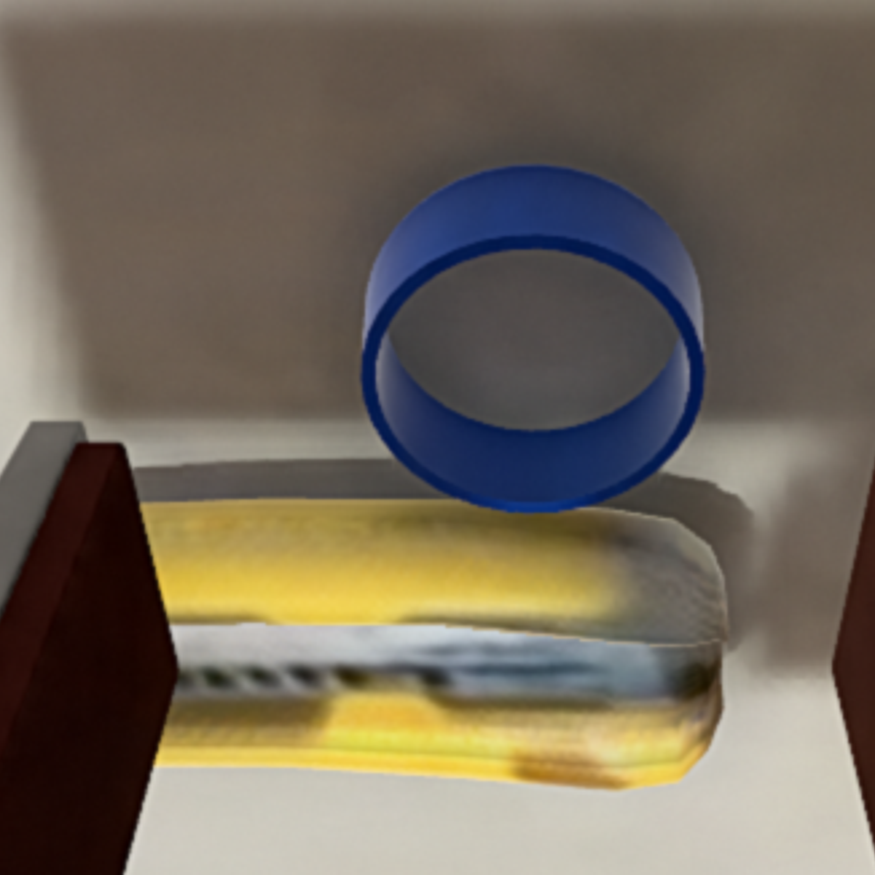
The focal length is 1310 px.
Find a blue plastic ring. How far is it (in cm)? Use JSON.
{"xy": [497, 452], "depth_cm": 13.6}
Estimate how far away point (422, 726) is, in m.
0.149
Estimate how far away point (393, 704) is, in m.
0.150
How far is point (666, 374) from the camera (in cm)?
13.2
